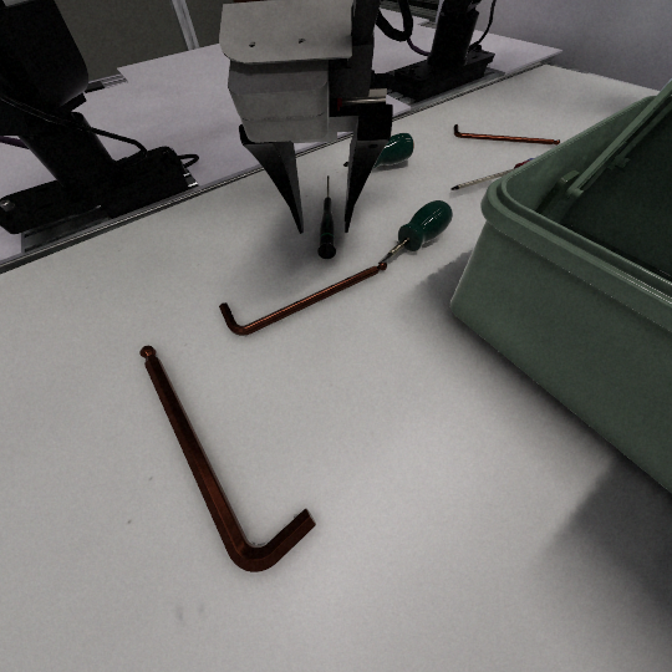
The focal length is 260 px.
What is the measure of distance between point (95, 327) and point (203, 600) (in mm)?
226

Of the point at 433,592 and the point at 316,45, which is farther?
the point at 433,592

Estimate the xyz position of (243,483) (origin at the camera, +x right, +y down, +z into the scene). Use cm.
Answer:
(-6.2, 9.5, 16.9)

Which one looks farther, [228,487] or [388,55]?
[388,55]

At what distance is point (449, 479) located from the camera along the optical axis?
0.175 metres

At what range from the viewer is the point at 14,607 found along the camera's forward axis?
5.39 inches

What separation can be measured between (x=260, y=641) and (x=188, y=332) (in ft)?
0.665

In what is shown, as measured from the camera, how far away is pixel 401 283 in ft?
0.834

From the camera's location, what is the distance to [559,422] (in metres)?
0.195

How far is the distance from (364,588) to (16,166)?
26.11 inches

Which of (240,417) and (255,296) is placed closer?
(240,417)

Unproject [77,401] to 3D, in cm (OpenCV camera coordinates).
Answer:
(-20.2, 5.0, 19.1)

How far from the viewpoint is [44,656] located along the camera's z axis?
0.130m

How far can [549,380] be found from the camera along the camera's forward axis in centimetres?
19.2

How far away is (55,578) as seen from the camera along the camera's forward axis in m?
0.143

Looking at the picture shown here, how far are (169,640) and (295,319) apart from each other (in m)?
0.203

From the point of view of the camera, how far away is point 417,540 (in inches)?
6.29
